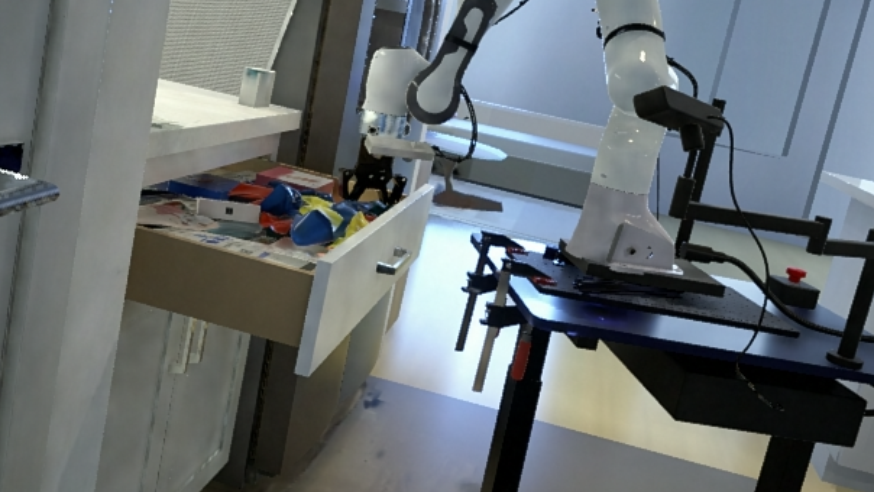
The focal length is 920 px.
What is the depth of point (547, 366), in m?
3.54
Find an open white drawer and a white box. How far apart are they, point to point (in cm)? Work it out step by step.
Open white drawer: pixel (348, 294), depth ≈ 131.6 cm
White box: pixel (248, 211), depth ≈ 149.5 cm
Gap across the image ≈ 21.0 cm
Depth gap = 149.5 - 131.6 = 17.9 cm
Straight-line distance = sqrt(gap across the image^2 + depth gap^2) = sqrt(21.0^2 + 17.9^2) = 27.6 cm
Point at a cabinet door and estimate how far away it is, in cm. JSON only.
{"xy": [191, 401], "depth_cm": 179.9}
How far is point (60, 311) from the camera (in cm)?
100.2
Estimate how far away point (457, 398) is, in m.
3.05
